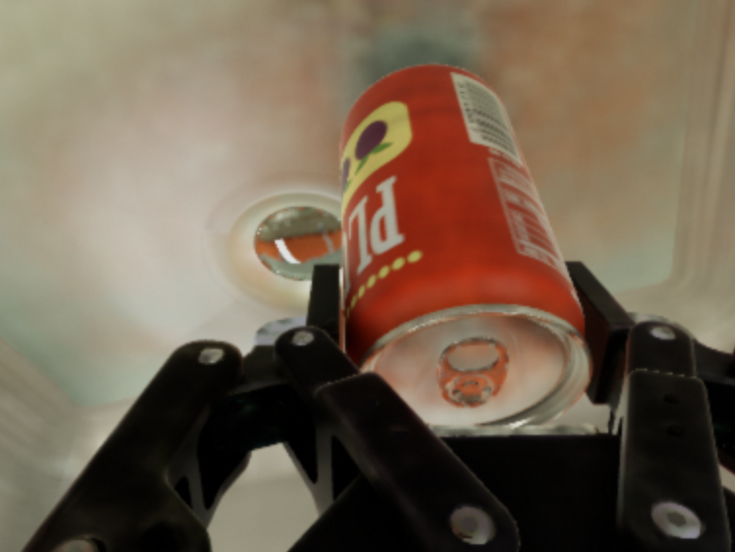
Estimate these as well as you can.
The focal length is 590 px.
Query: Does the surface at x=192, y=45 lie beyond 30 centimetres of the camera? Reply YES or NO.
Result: NO
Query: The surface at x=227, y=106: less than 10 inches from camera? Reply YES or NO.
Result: YES
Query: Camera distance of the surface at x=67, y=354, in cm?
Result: 30.9 centimetres
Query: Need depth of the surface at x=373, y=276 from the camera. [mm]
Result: 134 millimetres
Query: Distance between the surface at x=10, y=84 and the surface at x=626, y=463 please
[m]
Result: 0.224 metres
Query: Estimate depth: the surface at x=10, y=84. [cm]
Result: 20.7 centimetres
